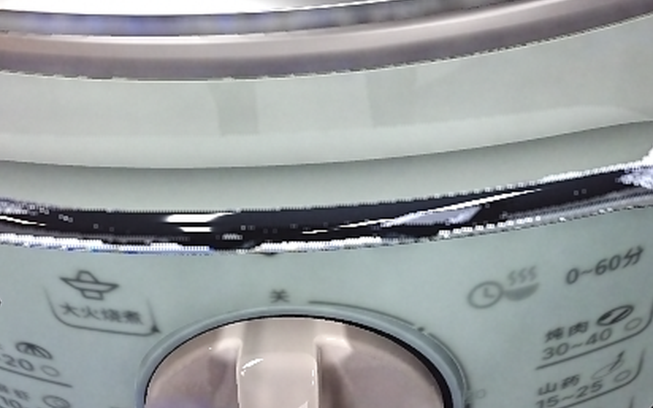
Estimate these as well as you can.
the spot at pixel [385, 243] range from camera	0.091 m
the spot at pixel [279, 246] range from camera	0.091 m
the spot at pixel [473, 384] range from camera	0.111 m
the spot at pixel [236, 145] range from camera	0.092 m
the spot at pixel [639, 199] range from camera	0.095 m
